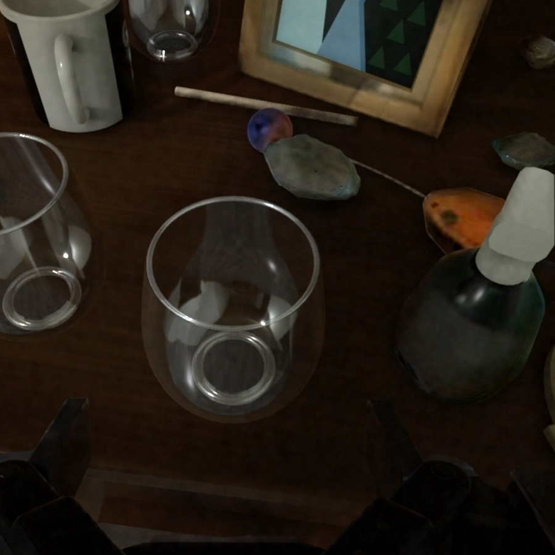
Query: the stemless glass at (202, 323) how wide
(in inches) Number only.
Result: 2.9
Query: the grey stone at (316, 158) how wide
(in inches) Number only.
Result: 1.5
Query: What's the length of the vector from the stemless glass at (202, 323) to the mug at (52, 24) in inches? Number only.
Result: 9.7
